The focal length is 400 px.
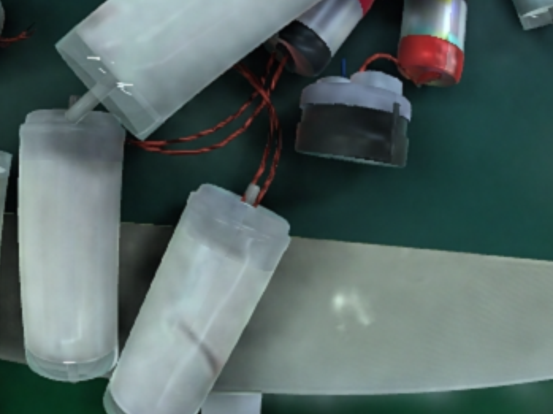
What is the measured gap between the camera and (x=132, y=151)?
0.267ft

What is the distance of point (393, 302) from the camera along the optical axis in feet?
0.307

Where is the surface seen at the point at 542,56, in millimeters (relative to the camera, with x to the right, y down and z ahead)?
(79, -44, 93)

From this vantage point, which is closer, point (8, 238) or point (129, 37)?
point (129, 37)

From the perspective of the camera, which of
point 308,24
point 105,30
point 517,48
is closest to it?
point 105,30

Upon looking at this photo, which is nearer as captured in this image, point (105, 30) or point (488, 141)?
point (105, 30)

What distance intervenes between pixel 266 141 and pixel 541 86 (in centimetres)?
8.2

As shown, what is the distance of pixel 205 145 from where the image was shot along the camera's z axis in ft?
0.274

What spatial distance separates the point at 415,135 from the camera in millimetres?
90

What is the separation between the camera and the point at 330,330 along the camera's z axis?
0.092 m

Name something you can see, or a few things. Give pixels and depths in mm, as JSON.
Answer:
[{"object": "tube assembly", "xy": [83, 346], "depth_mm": 65}, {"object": "long flat strip", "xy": [444, 316], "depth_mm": 97}]

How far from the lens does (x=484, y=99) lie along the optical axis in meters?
0.092

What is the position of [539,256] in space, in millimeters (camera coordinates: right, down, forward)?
(79, 12, 101)

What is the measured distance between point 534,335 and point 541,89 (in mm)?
72

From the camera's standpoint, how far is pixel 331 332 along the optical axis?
9.2cm

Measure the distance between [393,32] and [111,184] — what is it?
0.235 ft

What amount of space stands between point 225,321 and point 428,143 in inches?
2.45

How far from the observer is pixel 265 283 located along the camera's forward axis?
0.234 feet
